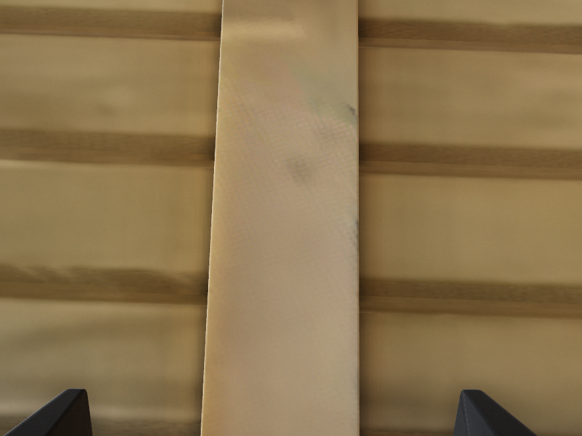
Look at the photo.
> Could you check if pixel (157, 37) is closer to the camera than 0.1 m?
no
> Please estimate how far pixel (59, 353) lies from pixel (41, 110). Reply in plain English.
I'd say 0.053 m.
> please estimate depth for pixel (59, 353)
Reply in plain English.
That's 0.147 m.
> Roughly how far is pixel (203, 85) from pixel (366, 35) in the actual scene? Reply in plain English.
The distance is about 0.039 m.
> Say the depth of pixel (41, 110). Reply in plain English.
Maybe 0.160 m.
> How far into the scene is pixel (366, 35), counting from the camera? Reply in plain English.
I'd estimate 0.168 m.
